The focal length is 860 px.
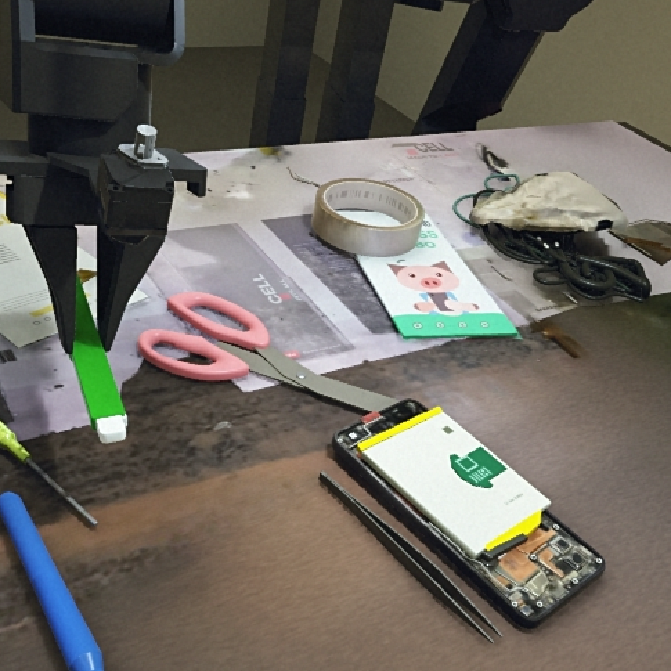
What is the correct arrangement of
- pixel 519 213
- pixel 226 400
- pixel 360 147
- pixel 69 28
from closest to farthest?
pixel 69 28, pixel 226 400, pixel 519 213, pixel 360 147

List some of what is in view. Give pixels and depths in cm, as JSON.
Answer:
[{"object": "pink scissors", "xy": [245, 360], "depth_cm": 57.5}, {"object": "disassembled black smartphone", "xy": [566, 556], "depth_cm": 47.6}]

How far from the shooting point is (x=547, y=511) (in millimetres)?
500

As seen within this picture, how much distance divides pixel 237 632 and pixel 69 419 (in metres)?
0.173

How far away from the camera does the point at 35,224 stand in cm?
39.4

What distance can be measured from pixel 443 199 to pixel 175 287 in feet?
1.049

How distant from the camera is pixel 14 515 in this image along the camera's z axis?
0.424 metres

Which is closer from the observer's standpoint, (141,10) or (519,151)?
(141,10)

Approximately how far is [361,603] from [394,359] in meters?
0.218

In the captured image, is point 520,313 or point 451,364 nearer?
point 451,364

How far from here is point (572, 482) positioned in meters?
0.540

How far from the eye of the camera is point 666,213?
0.917 metres

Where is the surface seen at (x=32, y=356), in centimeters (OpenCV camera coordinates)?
(-19.2, 1.3, 54.5)

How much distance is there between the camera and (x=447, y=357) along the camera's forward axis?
0.628m

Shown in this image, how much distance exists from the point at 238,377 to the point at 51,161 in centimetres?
21.6

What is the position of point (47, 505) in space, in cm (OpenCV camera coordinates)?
(-15.1, 9.0, 44.9)

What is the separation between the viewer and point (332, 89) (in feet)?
3.758

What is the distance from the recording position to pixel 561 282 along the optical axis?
2.414ft
